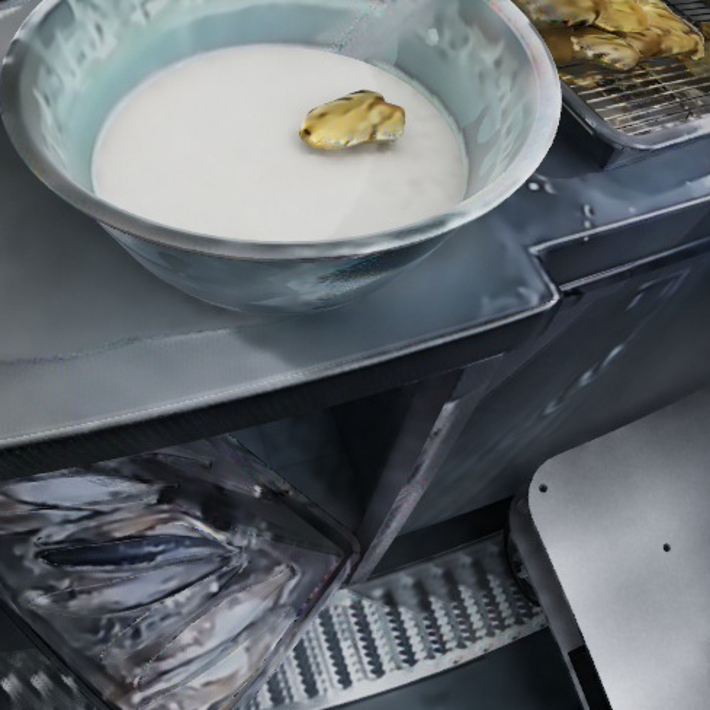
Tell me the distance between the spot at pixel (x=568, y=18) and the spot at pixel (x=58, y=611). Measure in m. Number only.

0.929

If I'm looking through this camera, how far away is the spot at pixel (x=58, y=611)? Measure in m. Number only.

0.829

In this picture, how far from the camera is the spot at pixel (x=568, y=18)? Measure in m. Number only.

0.412

